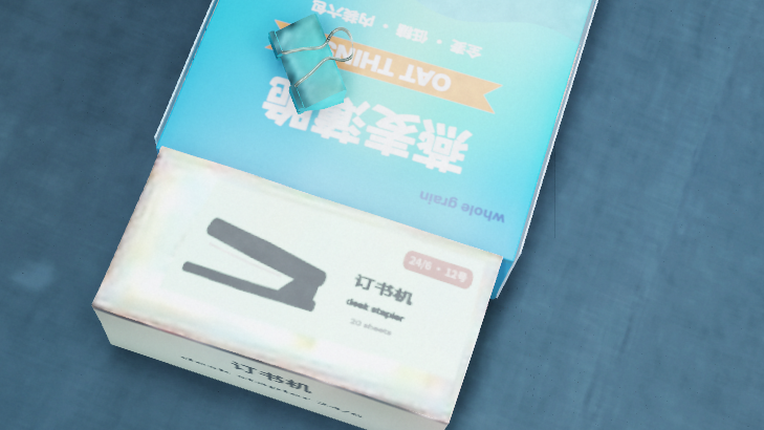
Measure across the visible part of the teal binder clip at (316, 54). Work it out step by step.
Actual size ≈ 3.4 cm
Edge pixels: (302, 18), (336, 104)
Size in pixels = √((336 − 302)² + (104 − 18)²) = 92 px
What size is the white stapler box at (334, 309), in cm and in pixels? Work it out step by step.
Actual size ≈ 12.6 cm
Edge pixels: (121, 238), (471, 355)
Size in pixels = √((471 − 121)² + (355 − 238)²) = 369 px
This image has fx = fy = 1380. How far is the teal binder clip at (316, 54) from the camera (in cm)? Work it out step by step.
Distance from the camera = focal length × actual size / size in pixels = 1380 × 3.4 / 92 = 51.0 cm
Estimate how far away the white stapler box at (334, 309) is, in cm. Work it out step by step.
Distance from the camera = focal length × actual size / size in pixels = 1380 × 12.6 / 369 = 47.1 cm
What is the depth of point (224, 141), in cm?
49.2
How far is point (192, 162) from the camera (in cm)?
48.3
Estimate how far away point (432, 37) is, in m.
0.518
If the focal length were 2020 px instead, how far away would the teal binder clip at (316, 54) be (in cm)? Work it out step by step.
Distance from the camera = focal length × actual size / size in pixels = 2020 × 3.4 / 92 = 74.7 cm
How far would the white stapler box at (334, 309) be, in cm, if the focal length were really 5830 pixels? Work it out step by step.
Distance from the camera = focal length × actual size / size in pixels = 5830 × 12.6 / 369 = 199.1 cm
